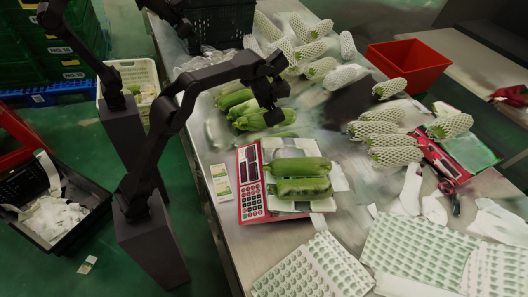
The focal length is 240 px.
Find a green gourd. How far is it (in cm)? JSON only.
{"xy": [322, 191], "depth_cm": 70.5}
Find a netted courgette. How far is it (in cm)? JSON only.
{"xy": [404, 154], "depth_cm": 98.1}
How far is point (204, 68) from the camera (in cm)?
57.2
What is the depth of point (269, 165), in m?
0.758
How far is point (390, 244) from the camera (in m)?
0.781
